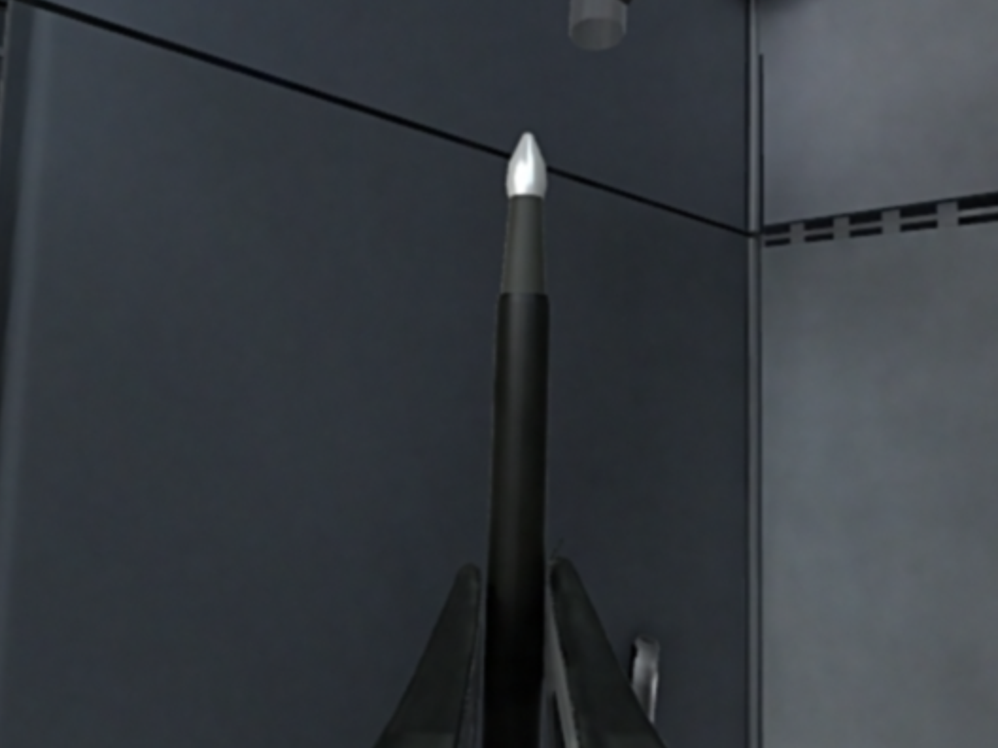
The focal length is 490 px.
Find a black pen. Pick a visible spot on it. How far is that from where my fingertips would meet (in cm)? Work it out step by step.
Where the fingertips would meet: pixel (514, 583), depth ≈ 9.3 cm
Black pen: pixel (528, 526), depth ≈ 8.6 cm
Forward = object depth − fingertip depth = 8.6 − 9.3 = -0.7 cm
Right of the fingertips ≈ 0.3 cm
Down from the fingertips ≈ -1.4 cm
Total distance = √(forward² + right² + down²) = √((-0.7)² + 0.3² + (-1.4)²) = 1.6 cm
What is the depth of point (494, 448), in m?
0.089
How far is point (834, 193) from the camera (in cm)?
30.1
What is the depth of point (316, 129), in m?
0.144
